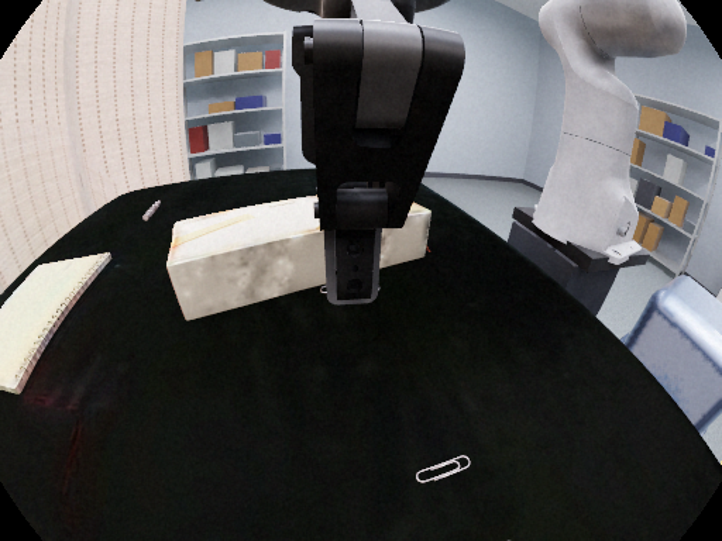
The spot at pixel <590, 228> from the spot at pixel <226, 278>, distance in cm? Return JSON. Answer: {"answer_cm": 40.4}
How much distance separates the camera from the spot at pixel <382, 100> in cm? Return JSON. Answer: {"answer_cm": 4.3}
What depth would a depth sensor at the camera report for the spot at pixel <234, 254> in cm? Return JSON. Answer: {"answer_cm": 18.2}
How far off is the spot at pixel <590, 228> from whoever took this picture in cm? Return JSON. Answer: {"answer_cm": 28.4}
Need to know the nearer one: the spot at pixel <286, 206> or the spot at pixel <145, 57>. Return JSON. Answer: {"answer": "spot at pixel <286, 206>"}
